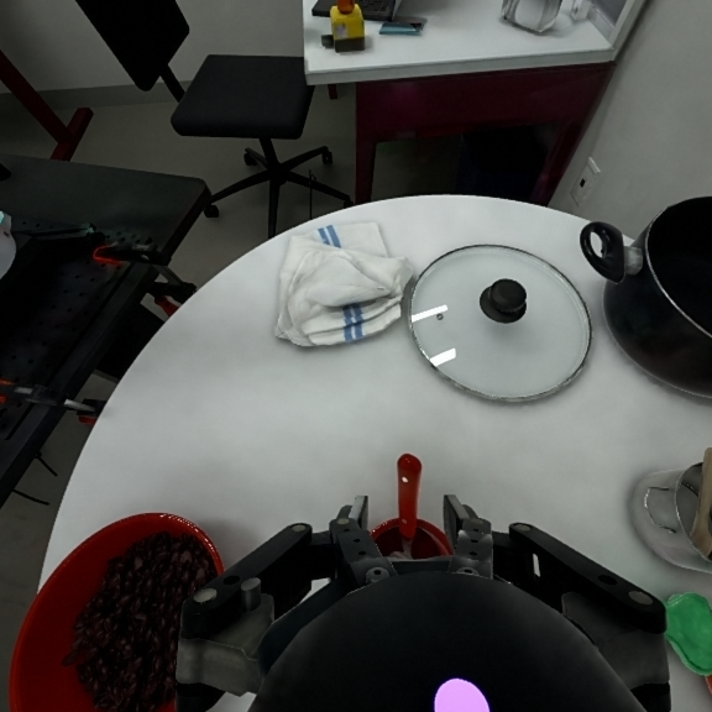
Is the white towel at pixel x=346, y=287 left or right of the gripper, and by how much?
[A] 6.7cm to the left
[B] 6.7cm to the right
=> A
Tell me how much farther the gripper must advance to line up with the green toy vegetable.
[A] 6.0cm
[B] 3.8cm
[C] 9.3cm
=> C
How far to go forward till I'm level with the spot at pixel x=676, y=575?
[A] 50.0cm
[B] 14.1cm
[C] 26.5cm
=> B
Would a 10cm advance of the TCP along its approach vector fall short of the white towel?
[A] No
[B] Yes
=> B
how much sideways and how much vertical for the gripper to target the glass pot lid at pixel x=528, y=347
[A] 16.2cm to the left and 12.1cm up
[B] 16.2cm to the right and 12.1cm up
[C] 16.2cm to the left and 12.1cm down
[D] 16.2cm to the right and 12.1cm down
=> B
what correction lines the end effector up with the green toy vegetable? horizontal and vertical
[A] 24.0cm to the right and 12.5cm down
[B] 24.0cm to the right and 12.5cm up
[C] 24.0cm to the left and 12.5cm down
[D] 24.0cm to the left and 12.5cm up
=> A
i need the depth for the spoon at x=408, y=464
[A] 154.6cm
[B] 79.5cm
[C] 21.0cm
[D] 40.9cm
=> C
